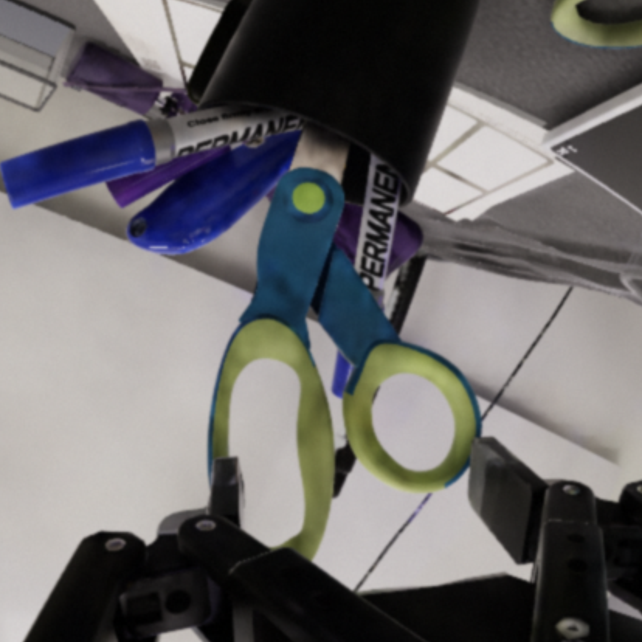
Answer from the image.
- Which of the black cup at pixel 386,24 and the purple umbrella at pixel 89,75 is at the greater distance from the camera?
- The purple umbrella
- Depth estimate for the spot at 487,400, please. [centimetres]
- 103.4 centimetres
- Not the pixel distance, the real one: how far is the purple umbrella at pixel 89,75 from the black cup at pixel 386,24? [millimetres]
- 330 millimetres
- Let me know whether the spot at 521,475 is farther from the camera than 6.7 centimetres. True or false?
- True
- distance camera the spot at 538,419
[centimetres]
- 115.9 centimetres
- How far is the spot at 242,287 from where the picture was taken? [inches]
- 27.6 inches
